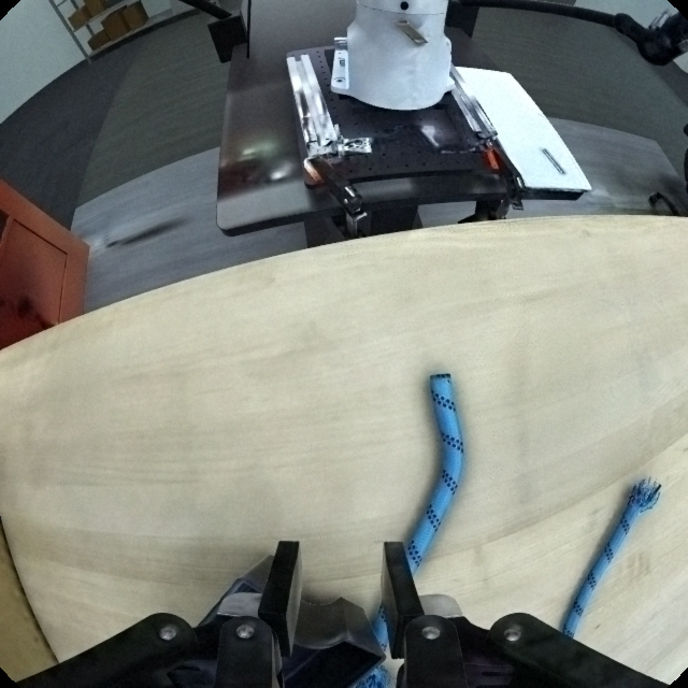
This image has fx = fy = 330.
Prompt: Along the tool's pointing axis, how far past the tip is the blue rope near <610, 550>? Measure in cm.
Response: In the gripper's forward direction, the gap from the tips to the blue rope near <610, 550> measures 6 cm.

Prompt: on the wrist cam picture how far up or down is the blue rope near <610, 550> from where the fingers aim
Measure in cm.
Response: On the wrist cam picture, the blue rope near <610, 550> is away from where the fingers aim, vertically, by 9 cm down.

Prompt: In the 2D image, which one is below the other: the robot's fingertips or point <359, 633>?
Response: Point <359, 633> appears below the robot's fingertips in the 2D image.

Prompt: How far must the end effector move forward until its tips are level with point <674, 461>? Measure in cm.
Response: The along-axis distance from the fingertips to point <674, 461> works out to 8 cm.

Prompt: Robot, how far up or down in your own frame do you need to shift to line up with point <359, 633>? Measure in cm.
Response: For the arm to point straight at point <359, 633>, its up/down shift in the gripper's own frame is 9 cm down.

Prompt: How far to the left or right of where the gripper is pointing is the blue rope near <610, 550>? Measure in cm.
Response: The sideways correction needed to align the end effector with the blue rope near <610, 550> is 21 cm right.

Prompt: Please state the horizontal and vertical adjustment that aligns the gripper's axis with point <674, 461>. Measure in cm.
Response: The sideways and vertical offset from the gripper's axis to point <674, 461> is 32 cm right and 4 cm down.

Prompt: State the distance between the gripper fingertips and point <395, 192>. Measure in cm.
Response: Point <395, 192> is located 41 cm from the end effector's fingertips.

